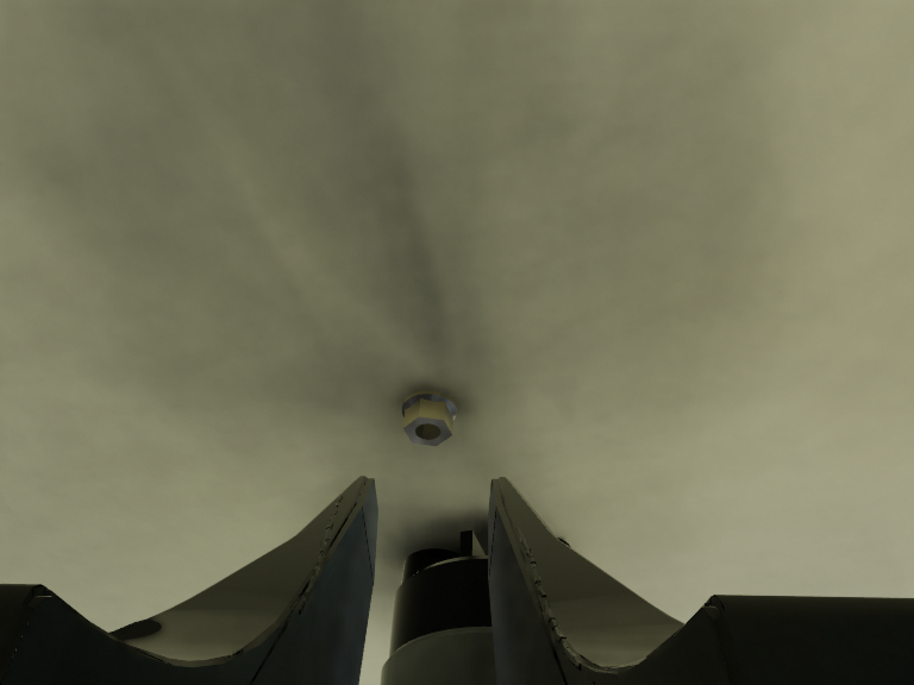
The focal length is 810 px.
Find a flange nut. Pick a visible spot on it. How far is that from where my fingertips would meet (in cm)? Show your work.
Where the fingertips would meet: pixel (430, 469), depth ≈ 14.3 cm
Flange nut: pixel (438, 412), depth ≈ 16.1 cm
Ahead = object depth - fingertip depth = 16.1 - 14.3 = 1.8 cm
Right of the fingertips ≈ 0.1 cm
Down from the fingertips ≈ -0.9 cm
Distance = √(ahead² + right² + down²) = √(1.8² + 0.1² + (-0.9)²) = 2.0 cm
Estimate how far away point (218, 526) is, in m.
0.202
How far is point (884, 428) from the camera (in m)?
0.169
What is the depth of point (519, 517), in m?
0.118
